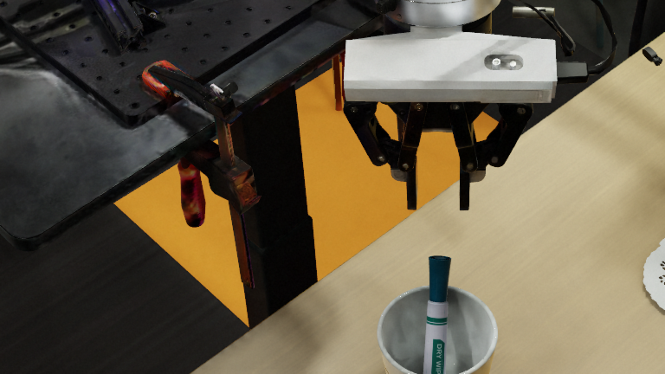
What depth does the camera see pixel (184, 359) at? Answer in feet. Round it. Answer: 7 ft
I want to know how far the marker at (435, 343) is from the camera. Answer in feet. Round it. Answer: 4 ft
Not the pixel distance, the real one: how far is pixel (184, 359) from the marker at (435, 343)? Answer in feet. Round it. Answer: 4 ft
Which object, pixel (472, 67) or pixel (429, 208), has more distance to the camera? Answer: pixel (429, 208)
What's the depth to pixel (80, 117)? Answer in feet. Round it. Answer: 4 ft
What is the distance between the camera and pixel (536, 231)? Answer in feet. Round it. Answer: 4 ft
